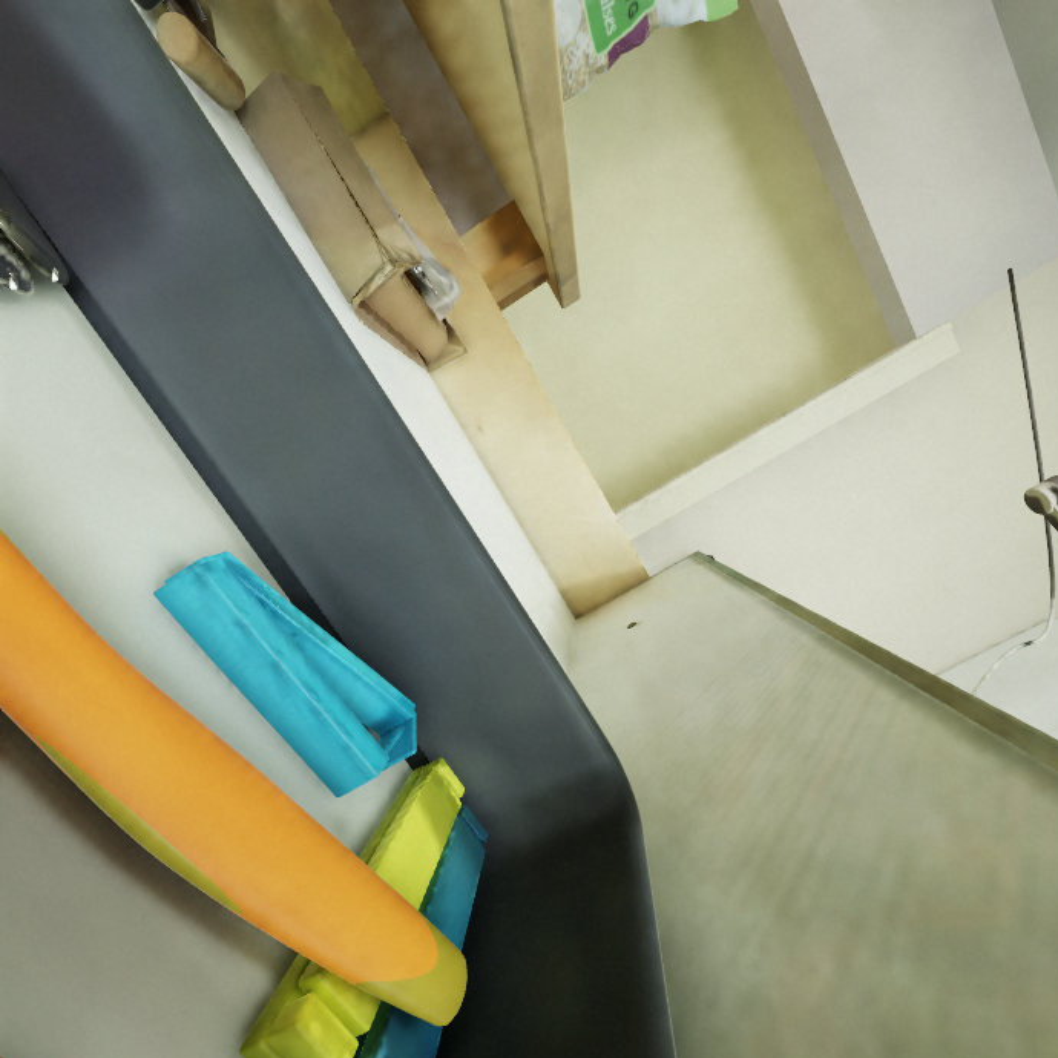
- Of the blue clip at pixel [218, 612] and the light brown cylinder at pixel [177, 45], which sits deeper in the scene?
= light brown cylinder
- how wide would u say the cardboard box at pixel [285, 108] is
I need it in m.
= 0.061
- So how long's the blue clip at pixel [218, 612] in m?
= 0.054
